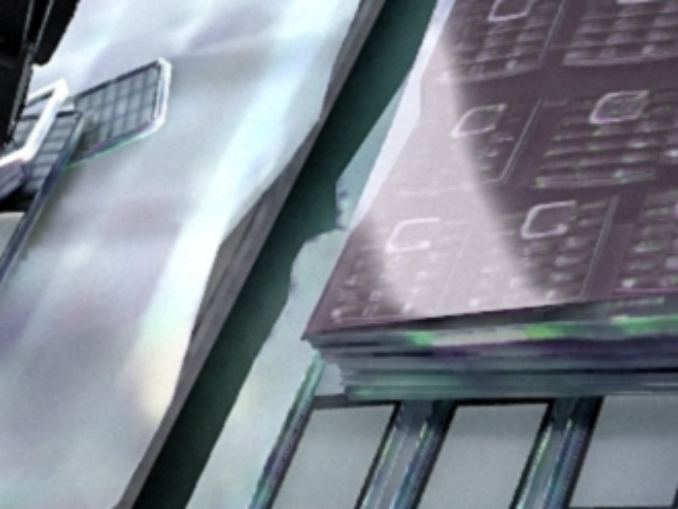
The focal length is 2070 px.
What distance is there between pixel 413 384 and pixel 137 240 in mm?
199

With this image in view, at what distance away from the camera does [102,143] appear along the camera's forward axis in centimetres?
98.6

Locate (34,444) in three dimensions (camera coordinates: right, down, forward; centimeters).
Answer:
(-12.4, 7.7, 84.1)

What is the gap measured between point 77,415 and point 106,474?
45 mm

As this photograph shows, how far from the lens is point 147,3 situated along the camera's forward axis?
107.7cm

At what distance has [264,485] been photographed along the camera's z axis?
79.5cm

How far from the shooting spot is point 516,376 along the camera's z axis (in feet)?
2.413

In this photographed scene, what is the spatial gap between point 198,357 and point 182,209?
0.074 m

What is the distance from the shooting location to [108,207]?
0.950 metres

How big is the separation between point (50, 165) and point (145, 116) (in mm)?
51

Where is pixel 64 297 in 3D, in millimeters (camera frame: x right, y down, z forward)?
(-121, 19, 911)

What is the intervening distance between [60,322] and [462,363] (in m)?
0.226

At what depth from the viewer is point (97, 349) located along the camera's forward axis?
869 mm

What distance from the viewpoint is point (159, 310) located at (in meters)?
0.868

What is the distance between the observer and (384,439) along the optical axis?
782 millimetres

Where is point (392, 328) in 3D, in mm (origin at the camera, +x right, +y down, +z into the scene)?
(19, 27, 749)

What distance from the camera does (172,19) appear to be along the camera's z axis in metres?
1.052
